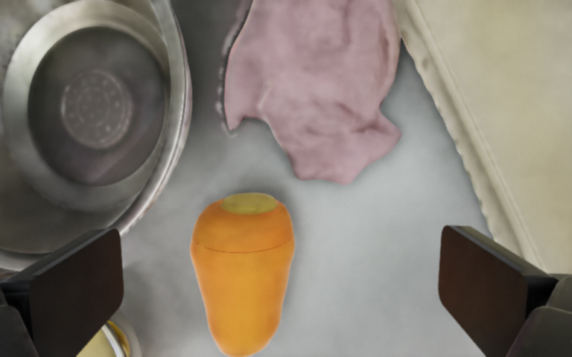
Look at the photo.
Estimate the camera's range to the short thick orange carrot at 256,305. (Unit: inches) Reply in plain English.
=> Along the camera's viewing axis, the short thick orange carrot at 256,305 is 10.3 inches out.
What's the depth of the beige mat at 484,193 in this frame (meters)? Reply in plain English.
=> From where the picture was taken, the beige mat at 484,193 is about 0.275 meters away.
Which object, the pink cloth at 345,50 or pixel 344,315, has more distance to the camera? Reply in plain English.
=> When the pink cloth at 345,50 and pixel 344,315 are compared by camera distance, the farther is pixel 344,315.
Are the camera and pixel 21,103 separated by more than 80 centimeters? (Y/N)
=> N.
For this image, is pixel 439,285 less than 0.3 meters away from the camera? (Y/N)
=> Y.
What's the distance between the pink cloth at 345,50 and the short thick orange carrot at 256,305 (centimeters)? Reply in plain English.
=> The distance from the pink cloth at 345,50 to the short thick orange carrot at 256,305 is 18.3 centimeters.
